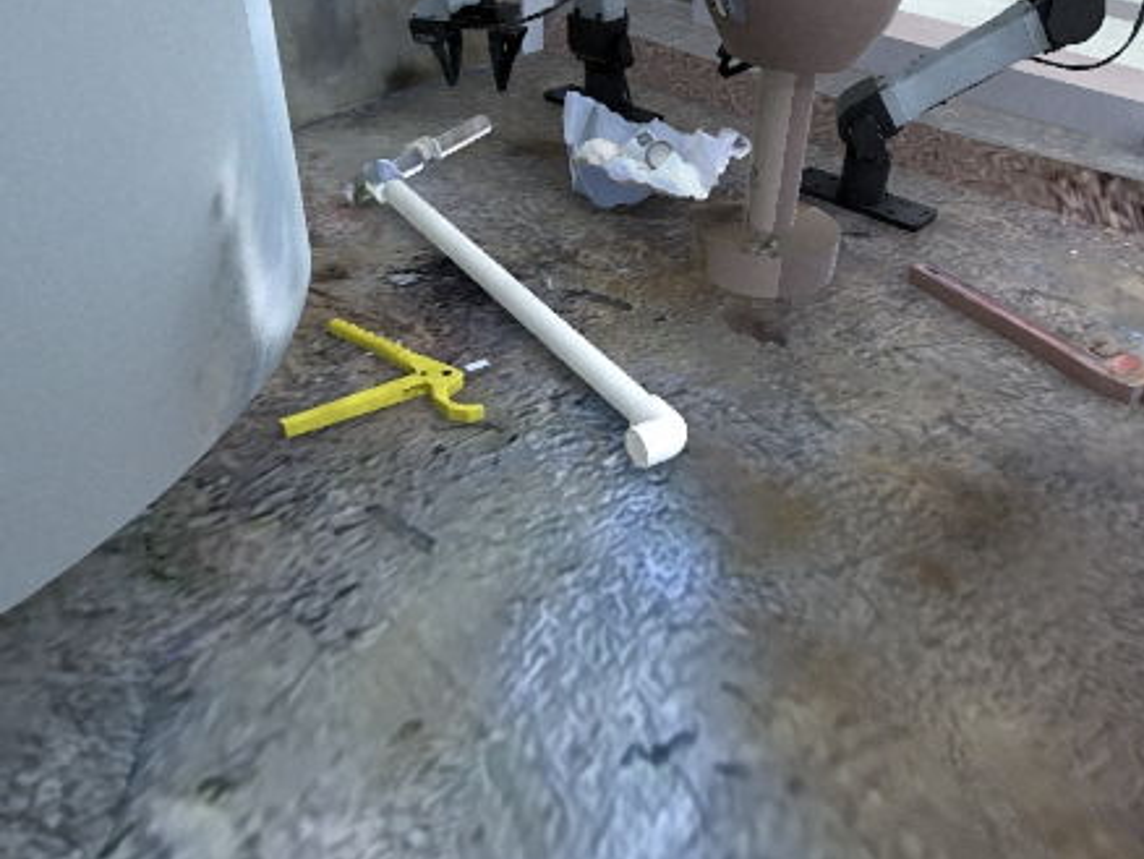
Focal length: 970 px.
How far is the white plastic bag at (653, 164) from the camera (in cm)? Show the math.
True size: about 19.6 cm
Edges: (567, 144), (717, 180)
Size in the image = sqrt((717 - 567)^2 + (180 - 144)^2) = 154 px
Depth = focal length * true size / size in the image = 970 * 19.6 / 154 = 123.5 cm
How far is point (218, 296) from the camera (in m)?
0.490
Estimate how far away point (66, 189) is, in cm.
38.0
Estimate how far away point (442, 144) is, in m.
1.310
